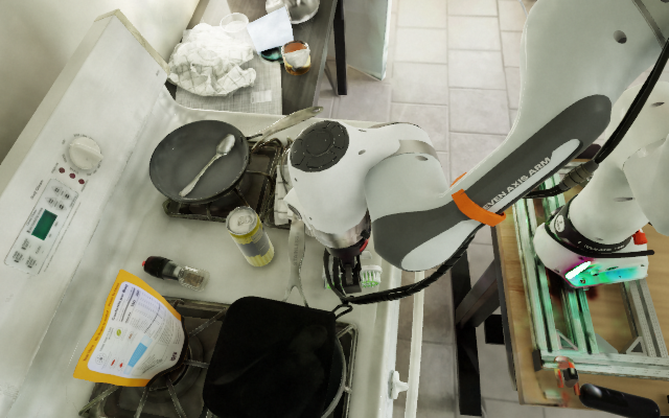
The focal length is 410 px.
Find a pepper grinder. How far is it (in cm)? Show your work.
Pixel: (158, 271)
Opposite edges: (143, 262), (207, 282)
Apparent span = sqrt((207 - 143)^2 + (282 - 262)^2) = 67 px
Real span: about 12.7 cm
Distance from the camera = focal length * real span / apparent span = 410 * 12.7 / 67 = 77.7 cm
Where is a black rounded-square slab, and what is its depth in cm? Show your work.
Pixel: (278, 354)
Opposite edges: (212, 354), (332, 365)
Apparent span = sqrt((332 - 212)^2 + (365 - 354)^2) = 121 px
Real span: about 17.6 cm
Distance from the camera = focal length * real span / apparent span = 410 * 17.6 / 121 = 59.6 cm
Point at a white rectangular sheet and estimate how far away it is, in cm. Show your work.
Pixel: (266, 39)
Opposite edges: (251, 39), (290, 22)
Apparent span = sqrt((290 - 251)^2 + (39 - 22)^2) = 43 px
Real span: about 14.2 cm
Distance from the camera = focal length * real span / apparent span = 410 * 14.2 / 43 = 135.4 cm
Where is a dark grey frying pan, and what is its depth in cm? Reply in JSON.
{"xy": [180, 161], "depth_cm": 88.1}
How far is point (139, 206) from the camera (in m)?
0.866
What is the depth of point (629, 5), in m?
0.306
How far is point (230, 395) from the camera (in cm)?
56.4
